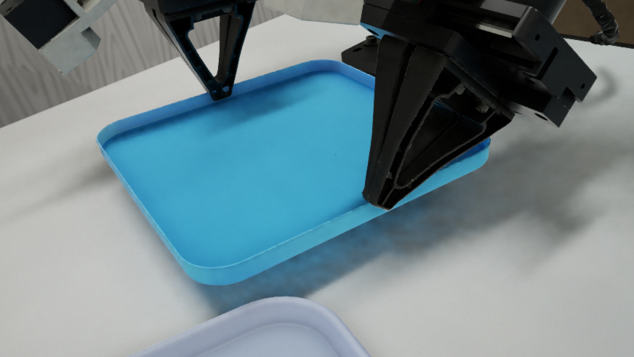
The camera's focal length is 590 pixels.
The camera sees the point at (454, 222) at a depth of 325 mm.
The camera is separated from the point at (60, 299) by 313 mm.
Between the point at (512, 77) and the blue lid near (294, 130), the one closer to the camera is the point at (512, 77).
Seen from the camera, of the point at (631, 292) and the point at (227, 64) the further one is the point at (227, 64).
